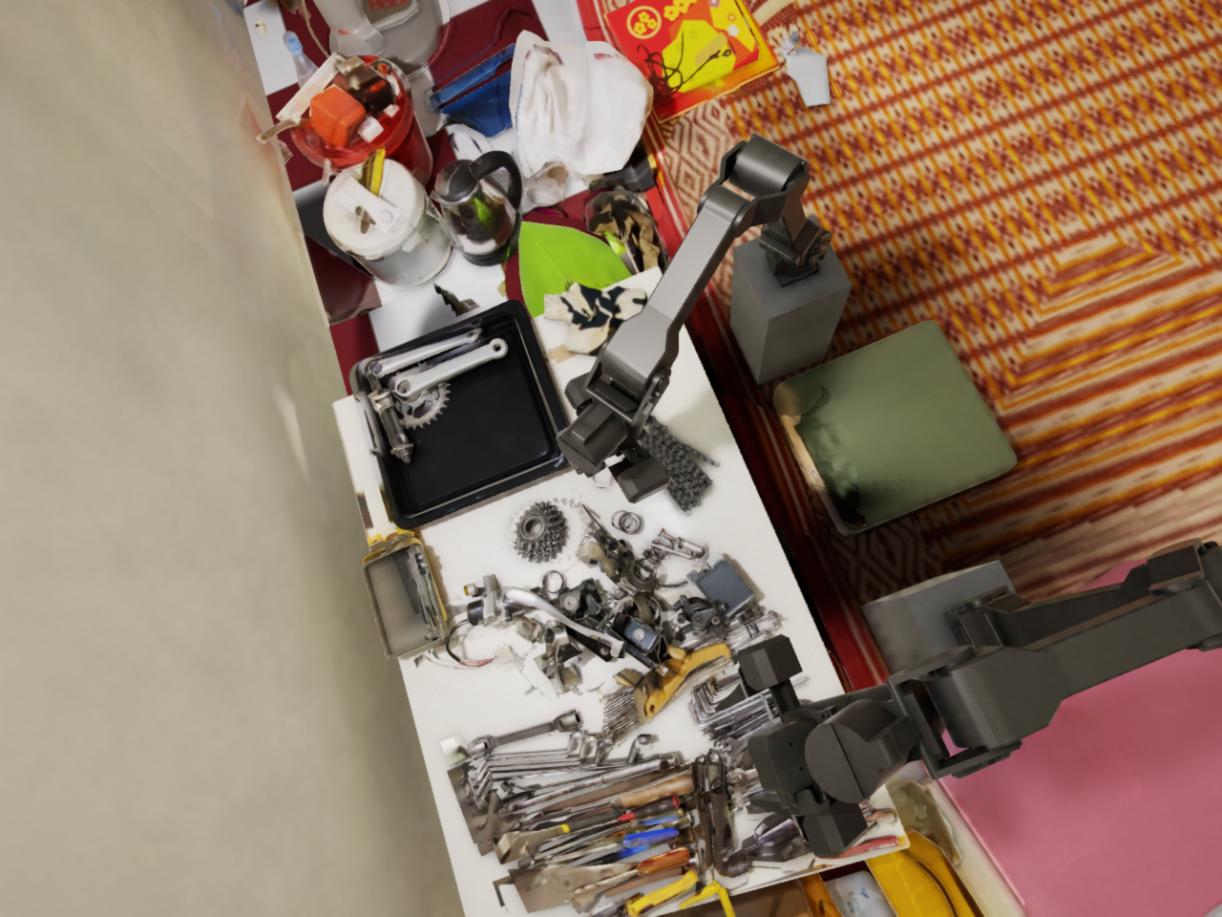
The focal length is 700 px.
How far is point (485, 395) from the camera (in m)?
1.138
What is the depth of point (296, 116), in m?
1.488
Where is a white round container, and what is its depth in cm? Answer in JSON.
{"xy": [416, 226], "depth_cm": 144.1}
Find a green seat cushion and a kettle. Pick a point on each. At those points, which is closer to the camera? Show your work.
Green seat cushion: pixel (905, 451), depth ≈ 124.7 cm
Kettle: pixel (467, 185), depth ≈ 141.5 cm
Comparison: 124.7 < 141.5
Answer: green seat cushion
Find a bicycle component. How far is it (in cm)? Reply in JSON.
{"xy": [622, 630], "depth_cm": 96.6}
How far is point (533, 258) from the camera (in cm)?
142.4
